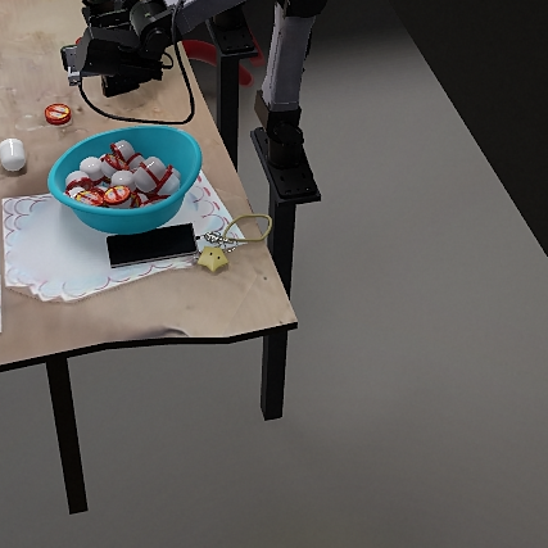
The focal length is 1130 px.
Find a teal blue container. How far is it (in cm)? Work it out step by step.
Location: (166, 137)
Edge pixels: (47, 180), (196, 180)
Size in pixels = 196 - 47 = 149 px
Actual size ≈ 25.5 cm
Depth = focal length * actual size / size in pixels = 1130 * 25.5 / 149 = 193.4 cm
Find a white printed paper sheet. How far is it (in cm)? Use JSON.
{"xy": [51, 267], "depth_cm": 191.9}
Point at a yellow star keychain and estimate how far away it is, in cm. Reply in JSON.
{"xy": [213, 262], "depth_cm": 191.3}
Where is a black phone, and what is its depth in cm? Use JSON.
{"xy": [139, 253], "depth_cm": 193.4}
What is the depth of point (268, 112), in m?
1.98
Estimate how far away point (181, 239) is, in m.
1.96
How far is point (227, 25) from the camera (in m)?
2.40
